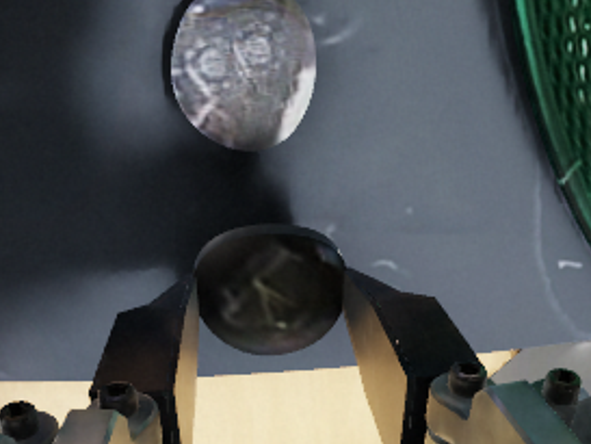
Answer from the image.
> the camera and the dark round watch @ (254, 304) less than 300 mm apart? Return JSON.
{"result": true}
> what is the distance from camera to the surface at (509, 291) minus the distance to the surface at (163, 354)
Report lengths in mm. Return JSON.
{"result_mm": 86}
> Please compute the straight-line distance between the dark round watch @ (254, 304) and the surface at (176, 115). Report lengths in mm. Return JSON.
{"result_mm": 53}
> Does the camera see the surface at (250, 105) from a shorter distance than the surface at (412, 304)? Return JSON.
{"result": false}
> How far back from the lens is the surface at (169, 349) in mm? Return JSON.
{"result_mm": 90}
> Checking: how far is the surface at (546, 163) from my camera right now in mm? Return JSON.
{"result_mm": 168}
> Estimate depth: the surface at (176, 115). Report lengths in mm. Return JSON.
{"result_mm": 151}
